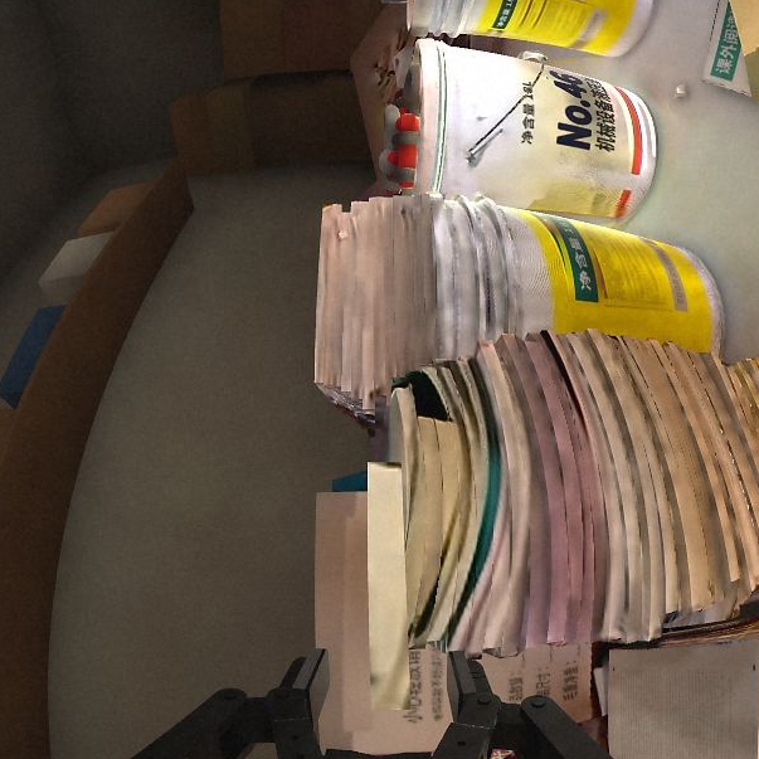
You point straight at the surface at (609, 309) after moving 22.4 cm to the right and 23.7 cm up.
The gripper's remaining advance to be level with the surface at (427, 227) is 19.9 cm.
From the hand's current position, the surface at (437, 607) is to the right.
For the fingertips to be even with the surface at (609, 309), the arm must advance 20.9 cm.
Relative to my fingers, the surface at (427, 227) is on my right.
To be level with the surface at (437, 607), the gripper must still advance 3.7 cm.
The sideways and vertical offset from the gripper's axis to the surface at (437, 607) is 2.4 cm to the right and 1.7 cm up.
